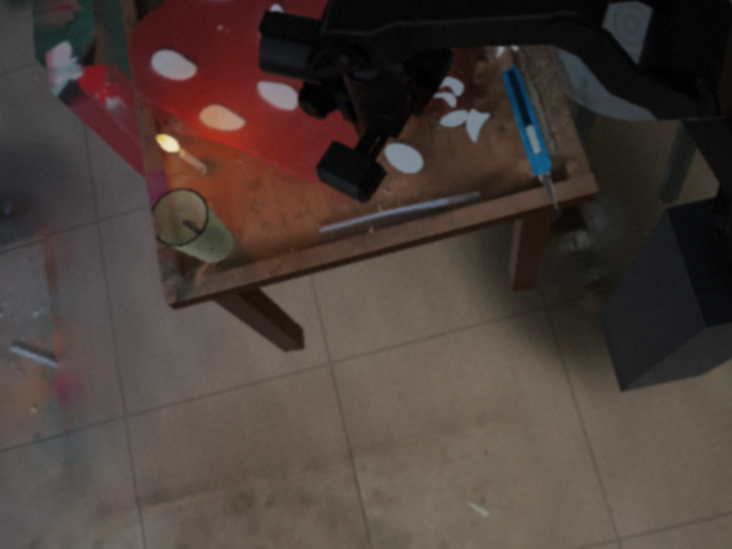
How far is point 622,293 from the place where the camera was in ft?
3.912

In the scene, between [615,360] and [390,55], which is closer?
[390,55]

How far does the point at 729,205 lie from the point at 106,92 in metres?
0.817

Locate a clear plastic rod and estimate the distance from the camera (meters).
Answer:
(374, 218), 0.924 meters

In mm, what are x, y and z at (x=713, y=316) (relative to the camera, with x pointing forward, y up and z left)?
(849, -45, -372)

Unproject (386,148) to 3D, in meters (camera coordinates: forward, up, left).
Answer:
(0.949, 0.152, -0.025)

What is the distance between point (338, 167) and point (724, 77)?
0.364m

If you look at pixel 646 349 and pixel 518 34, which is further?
pixel 646 349

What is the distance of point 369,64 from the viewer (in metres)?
0.657

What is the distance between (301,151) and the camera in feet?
3.119

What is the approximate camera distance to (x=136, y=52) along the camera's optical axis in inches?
39.86

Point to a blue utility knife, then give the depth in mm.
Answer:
[532,138], 916 mm

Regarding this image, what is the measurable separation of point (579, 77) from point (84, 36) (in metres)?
0.714

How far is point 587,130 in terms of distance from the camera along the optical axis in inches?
45.87

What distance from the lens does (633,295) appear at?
3.696ft

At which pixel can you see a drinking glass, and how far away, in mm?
(210, 226), 852 mm

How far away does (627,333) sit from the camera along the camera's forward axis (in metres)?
1.221

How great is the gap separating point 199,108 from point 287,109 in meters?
0.112

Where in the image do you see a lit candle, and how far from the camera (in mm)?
(170, 146), 895 mm

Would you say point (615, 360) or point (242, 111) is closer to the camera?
point (242, 111)

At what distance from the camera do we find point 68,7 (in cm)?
117.8
